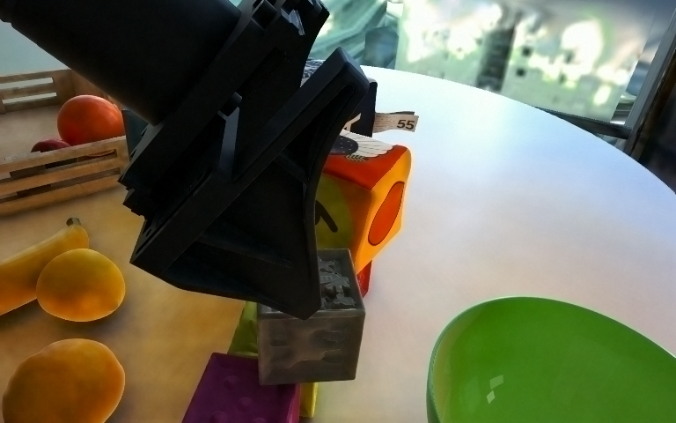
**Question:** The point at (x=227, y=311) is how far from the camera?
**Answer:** Approximately 37.6 cm

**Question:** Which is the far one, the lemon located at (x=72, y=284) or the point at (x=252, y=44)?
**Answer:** The lemon located at (x=72, y=284)

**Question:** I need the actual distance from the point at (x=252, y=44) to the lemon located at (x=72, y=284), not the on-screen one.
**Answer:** Approximately 26.1 cm

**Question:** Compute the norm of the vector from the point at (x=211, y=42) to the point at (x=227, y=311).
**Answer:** Approximately 26.3 cm

